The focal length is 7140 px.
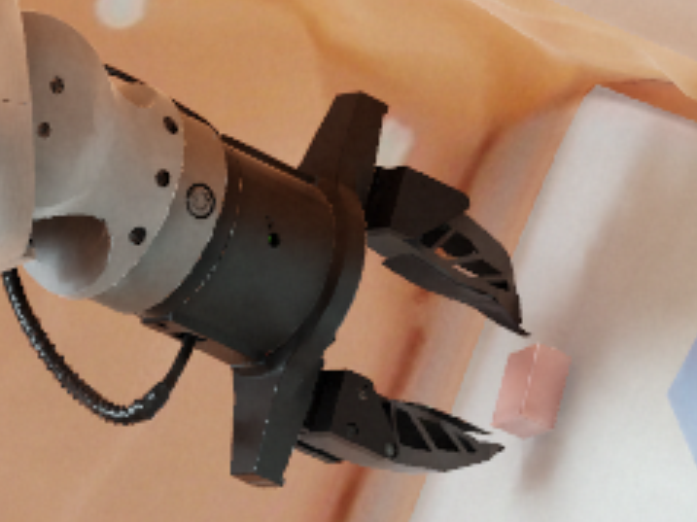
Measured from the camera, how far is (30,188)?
7.986 feet

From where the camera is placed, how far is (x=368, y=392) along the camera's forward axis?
2597 mm

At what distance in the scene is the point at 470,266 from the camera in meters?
2.658

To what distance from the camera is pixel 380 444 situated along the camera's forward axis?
2.598 m

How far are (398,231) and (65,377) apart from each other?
13.3 cm

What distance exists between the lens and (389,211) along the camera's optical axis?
260.9cm

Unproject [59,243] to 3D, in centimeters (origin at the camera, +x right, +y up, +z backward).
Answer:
(-10.3, 0.6, -255.0)

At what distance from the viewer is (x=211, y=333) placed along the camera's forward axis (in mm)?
2567

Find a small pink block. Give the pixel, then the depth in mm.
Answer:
(529,374), 2641 mm

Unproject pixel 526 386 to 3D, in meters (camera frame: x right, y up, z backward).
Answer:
(0.066, -0.046, -2.640)

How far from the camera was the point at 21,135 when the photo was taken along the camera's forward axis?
7.935ft

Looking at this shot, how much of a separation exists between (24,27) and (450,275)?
0.236 metres

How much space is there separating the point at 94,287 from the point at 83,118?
0.258 ft

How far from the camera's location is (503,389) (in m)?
2.664
